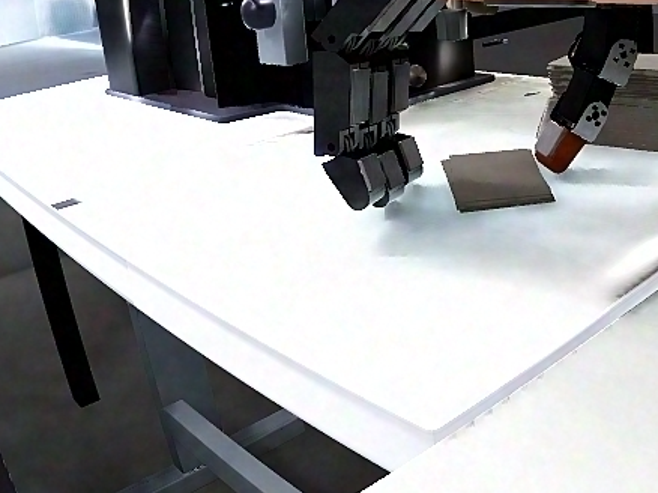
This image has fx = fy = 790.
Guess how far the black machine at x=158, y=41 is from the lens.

Somewhere near 978 millimeters.

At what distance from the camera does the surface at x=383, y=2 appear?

Approximately 428 millimeters.

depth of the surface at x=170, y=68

Looks like 990 millimeters.

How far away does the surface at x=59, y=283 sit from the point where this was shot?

The camera is 1627 millimeters from the surface at x=59, y=283.

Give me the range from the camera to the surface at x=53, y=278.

It's 1616 millimeters away.

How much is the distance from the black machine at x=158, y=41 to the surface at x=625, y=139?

About 634 millimeters, straight-line.

